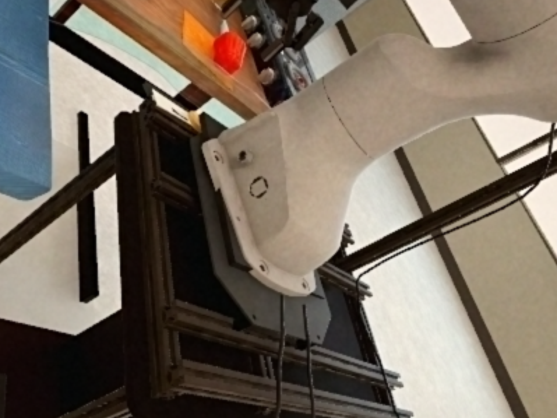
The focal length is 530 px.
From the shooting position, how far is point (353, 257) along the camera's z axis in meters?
0.82

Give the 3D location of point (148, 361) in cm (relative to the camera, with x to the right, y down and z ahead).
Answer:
(-11.3, 13.2, 44.6)

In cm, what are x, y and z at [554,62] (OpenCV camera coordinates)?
(24.2, -12.9, 49.4)

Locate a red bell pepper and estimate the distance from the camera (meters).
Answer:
(224, 48), 0.774 meters

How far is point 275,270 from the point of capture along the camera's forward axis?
56.0 cm

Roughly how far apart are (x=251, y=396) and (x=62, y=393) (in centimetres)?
60.2

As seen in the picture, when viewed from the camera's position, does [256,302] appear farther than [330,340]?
No

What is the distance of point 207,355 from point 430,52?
370mm

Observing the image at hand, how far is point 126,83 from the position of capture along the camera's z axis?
3.873 feet

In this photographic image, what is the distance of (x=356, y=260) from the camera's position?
80.6cm

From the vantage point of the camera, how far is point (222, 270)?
0.50 m

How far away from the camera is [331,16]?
125.2 centimetres

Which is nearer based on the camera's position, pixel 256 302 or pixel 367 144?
pixel 256 302

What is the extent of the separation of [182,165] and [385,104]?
0.26 m

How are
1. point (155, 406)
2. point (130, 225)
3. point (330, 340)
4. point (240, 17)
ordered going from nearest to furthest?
point (155, 406) < point (130, 225) < point (330, 340) < point (240, 17)

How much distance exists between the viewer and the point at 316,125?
0.55 metres

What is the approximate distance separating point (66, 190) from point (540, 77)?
0.54 meters

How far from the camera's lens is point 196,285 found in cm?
55.5
